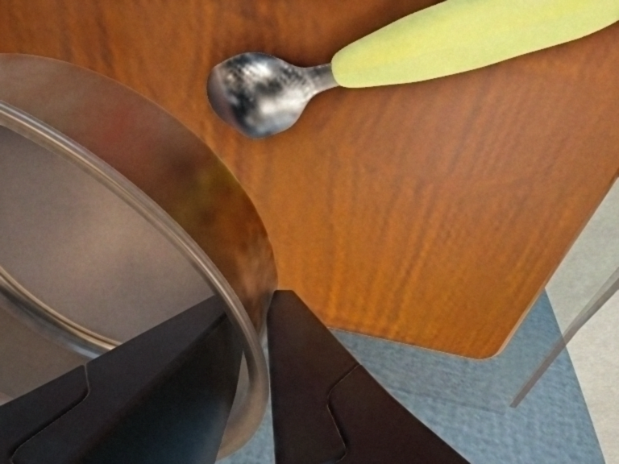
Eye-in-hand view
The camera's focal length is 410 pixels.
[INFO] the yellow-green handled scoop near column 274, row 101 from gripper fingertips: 3.4 inches
